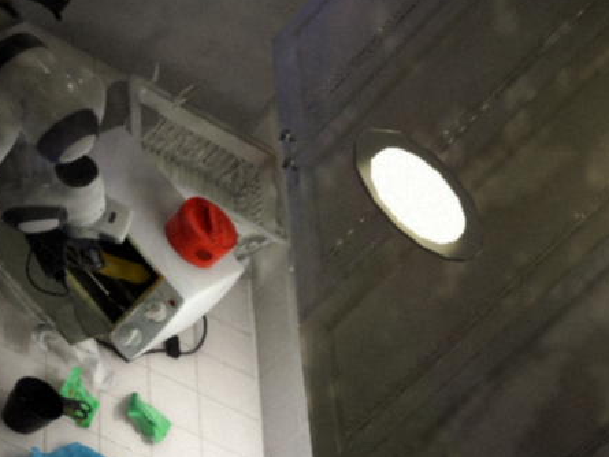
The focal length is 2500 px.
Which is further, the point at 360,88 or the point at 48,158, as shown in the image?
the point at 360,88

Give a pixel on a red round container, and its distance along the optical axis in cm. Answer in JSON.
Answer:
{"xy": [221, 238], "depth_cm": 447.8}

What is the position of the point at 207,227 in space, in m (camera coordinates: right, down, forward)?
(-0.174, -0.001, 4.465)

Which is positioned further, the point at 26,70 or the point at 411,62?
the point at 411,62

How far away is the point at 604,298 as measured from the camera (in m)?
3.36

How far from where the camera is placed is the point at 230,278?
4.53m

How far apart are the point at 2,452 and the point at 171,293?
45.5cm

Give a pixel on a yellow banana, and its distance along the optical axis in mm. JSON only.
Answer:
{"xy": [137, 271], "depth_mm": 4521}

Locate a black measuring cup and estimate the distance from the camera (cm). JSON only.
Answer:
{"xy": [49, 405], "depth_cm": 422.3}

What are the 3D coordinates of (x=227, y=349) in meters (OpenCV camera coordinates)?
(-0.145, 0.229, 4.735)

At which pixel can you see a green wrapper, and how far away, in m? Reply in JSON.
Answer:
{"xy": [141, 413], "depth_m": 4.407}

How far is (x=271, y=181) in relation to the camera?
16.285 feet

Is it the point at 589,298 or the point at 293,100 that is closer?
the point at 589,298

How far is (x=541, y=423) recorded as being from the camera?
3361 mm

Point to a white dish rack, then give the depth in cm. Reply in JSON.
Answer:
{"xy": [219, 130], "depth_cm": 496.7}

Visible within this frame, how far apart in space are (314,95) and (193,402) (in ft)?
2.08

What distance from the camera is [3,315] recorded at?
436.5cm

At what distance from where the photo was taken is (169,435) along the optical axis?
4.45 metres

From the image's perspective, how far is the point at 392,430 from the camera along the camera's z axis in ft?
12.04

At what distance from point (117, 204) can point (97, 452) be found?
0.43m

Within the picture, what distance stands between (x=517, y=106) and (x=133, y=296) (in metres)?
1.05

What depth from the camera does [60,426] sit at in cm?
427.1

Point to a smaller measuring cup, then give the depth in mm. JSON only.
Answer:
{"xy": [7, 412], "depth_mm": 4164}
